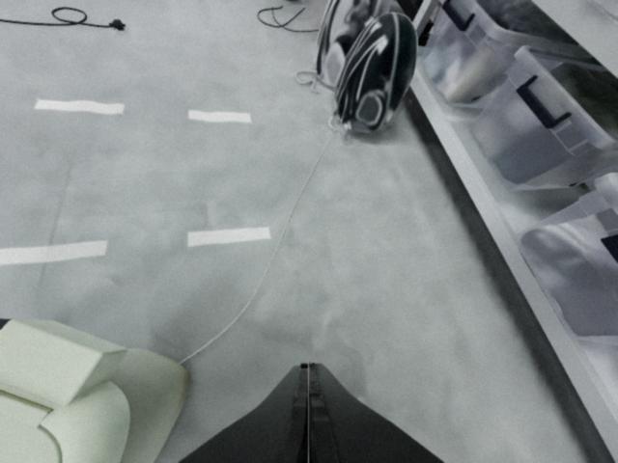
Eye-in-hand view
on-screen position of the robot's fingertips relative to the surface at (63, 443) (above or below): above
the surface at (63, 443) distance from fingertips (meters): 0.29
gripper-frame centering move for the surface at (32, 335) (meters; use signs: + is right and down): [-0.29, 0.06]
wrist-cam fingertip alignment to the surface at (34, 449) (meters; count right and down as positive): [-0.24, 0.14]
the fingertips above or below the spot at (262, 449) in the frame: above
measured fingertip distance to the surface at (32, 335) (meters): 0.33
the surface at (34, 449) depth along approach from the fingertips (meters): 0.11
